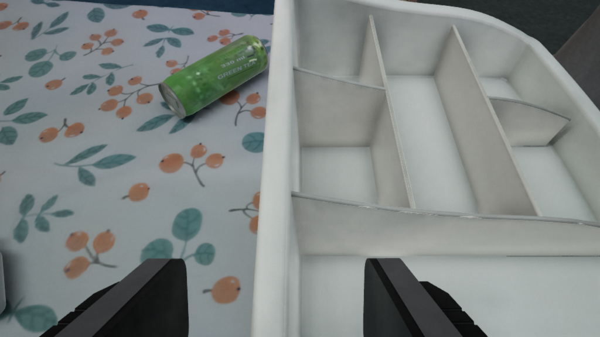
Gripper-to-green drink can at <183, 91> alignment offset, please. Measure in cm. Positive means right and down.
-13.9, -8.1

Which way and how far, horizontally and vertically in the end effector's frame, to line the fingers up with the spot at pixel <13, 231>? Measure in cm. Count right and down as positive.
-30.0, 7.4

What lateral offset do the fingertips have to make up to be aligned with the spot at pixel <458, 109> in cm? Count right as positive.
8.9

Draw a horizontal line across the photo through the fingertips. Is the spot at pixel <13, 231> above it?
yes

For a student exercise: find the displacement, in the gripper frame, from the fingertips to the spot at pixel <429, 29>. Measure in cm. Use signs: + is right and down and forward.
7.7, -9.2, 13.1

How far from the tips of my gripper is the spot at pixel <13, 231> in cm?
42.1

